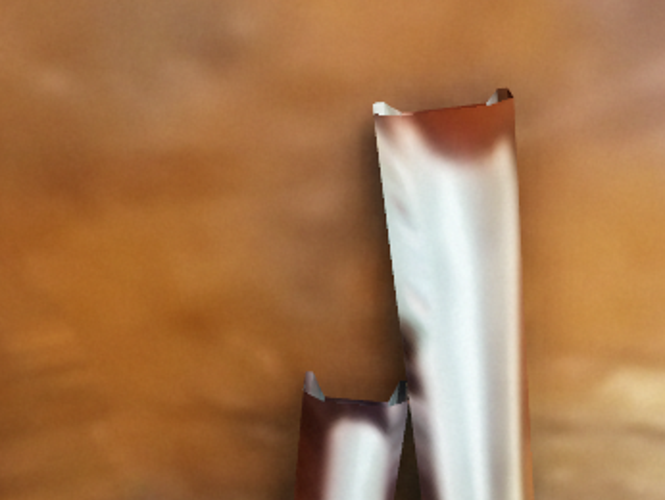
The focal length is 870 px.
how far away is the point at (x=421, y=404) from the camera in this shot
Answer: 7.6 cm
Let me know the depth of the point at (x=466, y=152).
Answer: 6.6 cm
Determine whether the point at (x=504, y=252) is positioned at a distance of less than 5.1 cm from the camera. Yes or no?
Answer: no
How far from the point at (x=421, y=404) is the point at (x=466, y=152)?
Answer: 2.3 cm
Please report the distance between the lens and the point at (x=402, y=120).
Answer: 6.5 cm
